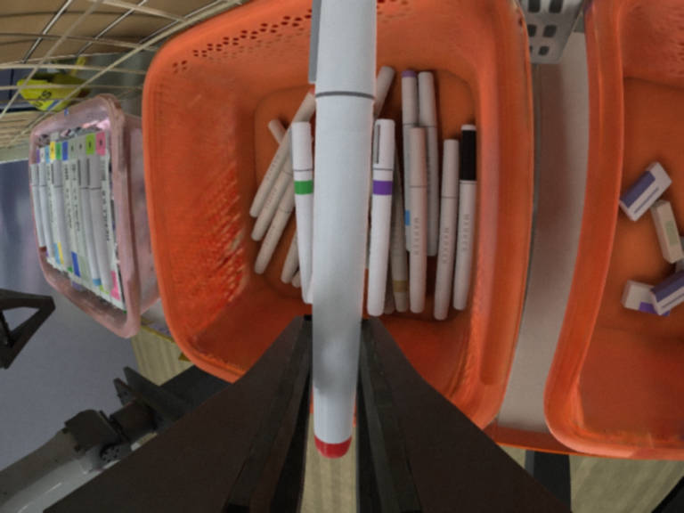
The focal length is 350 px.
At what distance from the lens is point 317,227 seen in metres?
0.081

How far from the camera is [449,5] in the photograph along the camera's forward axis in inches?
5.41

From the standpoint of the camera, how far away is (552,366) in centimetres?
14.5

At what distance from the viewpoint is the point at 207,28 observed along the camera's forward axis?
175mm

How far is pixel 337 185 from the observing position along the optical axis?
7.6cm

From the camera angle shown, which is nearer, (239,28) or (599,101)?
(599,101)

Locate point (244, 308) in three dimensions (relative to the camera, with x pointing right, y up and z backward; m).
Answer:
(-0.087, -0.047, -0.304)

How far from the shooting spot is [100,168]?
275 millimetres

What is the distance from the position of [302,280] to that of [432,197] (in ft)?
0.387

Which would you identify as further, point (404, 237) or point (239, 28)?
point (404, 237)

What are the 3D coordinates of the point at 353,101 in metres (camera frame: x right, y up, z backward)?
(0.002, 0.033, -0.071)

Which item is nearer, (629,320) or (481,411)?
(481,411)

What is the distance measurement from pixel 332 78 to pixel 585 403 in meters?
0.206

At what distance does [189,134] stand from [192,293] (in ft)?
0.420

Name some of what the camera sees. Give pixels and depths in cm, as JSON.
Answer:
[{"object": "white marker", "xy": [341, 170], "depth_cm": 7.5}, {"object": "long flat packet", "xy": [50, 205], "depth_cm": 37.8}]

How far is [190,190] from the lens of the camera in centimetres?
25.5

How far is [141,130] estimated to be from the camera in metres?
0.289

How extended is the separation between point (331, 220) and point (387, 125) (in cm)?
16.2
